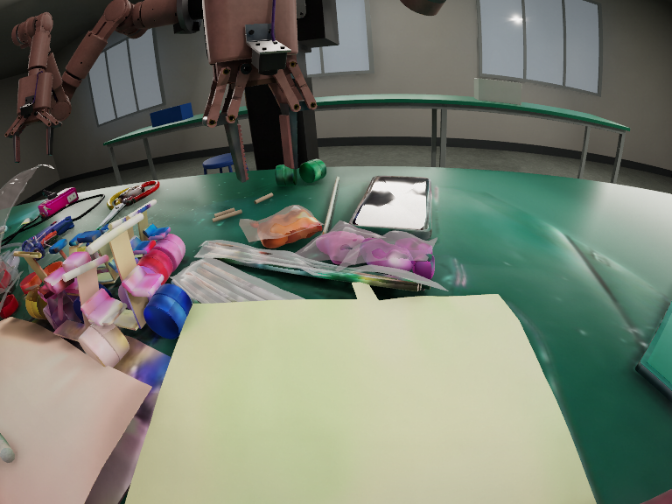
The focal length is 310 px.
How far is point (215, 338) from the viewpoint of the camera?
0.593 ft

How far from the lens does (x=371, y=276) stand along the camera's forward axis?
0.22 metres

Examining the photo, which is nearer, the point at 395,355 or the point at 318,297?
the point at 395,355

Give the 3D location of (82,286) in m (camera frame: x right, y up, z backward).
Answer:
(-0.172, -0.024, -0.163)

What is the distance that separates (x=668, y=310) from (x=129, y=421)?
14.86 inches

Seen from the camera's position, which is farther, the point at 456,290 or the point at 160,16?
the point at 160,16

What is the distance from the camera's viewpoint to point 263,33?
0.730 ft

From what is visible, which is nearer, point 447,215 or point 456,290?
point 456,290

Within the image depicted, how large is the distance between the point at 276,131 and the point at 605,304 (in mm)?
709

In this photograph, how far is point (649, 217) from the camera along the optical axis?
11.57 inches

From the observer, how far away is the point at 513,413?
0.13 m

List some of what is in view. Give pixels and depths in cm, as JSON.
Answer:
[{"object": "craft model", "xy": [107, 334], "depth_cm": 16.0}, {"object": "purple clay", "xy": [387, 253], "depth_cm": 22.8}, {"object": "orange packet", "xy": [288, 221], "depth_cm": 28.0}, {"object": "pink clay", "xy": [337, 249], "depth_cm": 25.3}]

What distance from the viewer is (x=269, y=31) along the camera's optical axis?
222 mm

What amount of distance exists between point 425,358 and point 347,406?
5.2cm

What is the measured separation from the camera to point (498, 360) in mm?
156

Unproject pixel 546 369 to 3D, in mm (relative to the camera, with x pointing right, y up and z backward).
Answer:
(124, -70, -146)

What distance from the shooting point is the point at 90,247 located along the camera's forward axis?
135 mm

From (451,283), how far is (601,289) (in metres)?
0.14
